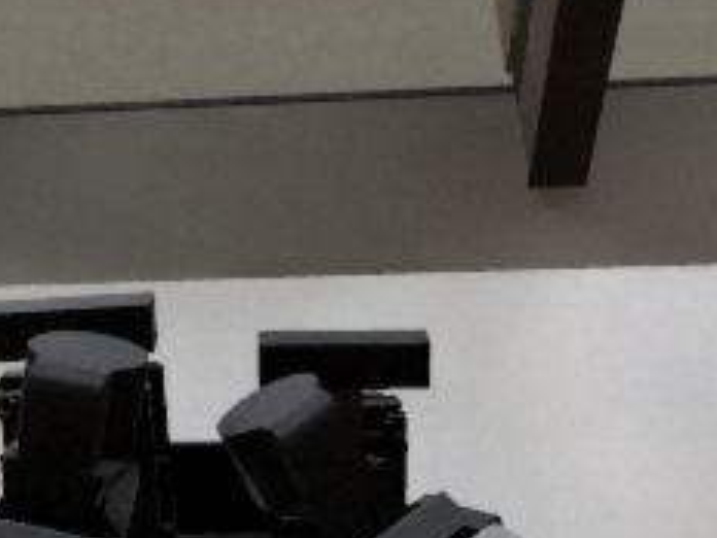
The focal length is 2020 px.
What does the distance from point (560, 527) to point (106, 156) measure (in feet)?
3.68

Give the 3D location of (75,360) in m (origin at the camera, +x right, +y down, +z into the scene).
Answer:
(-0.130, 0.042, 0.919)

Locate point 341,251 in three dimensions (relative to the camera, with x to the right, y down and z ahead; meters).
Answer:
(-0.019, -0.019, 2.271)

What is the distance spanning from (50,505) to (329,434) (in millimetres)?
144

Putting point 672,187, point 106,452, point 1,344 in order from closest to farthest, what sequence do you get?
point 106,452
point 1,344
point 672,187

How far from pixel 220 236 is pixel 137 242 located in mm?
94

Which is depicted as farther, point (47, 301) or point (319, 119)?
point (319, 119)

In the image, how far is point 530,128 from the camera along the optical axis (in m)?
2.32

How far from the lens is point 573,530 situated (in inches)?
53.07

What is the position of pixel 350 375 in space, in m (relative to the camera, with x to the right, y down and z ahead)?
(-0.004, 0.056, 1.056)

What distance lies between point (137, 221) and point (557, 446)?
99.7 cm

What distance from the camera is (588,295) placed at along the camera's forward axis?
1.46 m

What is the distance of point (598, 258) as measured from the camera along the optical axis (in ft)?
7.47

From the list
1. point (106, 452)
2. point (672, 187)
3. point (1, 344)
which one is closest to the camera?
point (106, 452)

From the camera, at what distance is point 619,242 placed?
2291mm

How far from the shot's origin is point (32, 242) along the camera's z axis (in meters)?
2.26

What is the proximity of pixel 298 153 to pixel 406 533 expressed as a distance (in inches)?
55.93

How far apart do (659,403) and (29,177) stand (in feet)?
3.62

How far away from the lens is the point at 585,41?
213.1cm

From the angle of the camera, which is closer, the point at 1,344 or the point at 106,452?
the point at 106,452

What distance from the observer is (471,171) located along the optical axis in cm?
234.3

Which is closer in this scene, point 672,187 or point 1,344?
point 1,344

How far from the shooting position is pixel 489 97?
240.9cm
